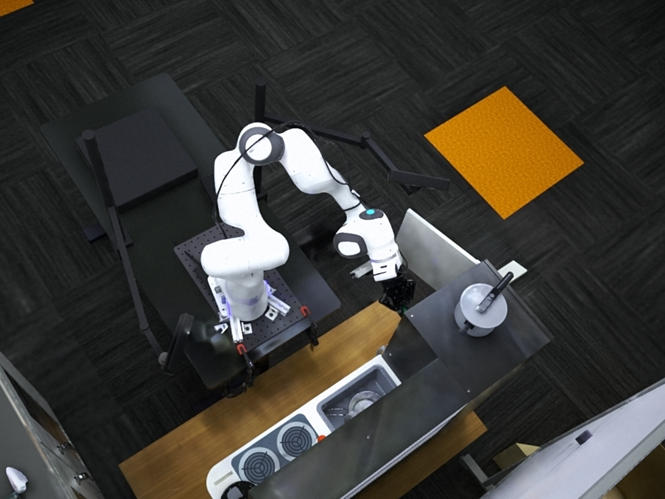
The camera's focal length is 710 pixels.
Distance (the spot at (132, 386), the tissue at (19, 483)):
3.9 feet.
Distance (the spot at (146, 141), the pressure cooker lid at (482, 309)):
4.6 feet.
Distance (the spot at (132, 166), the spot at (287, 446)):
3.7 feet.
Distance (the spot at (398, 477), the spot at (354, 128)):
5.9 feet.
the spot at (398, 477) observed depth:
8.6 feet.
more distant: the pressure cooker lid at (482, 309) or the spot at (354, 128):
The spot at (354, 128).
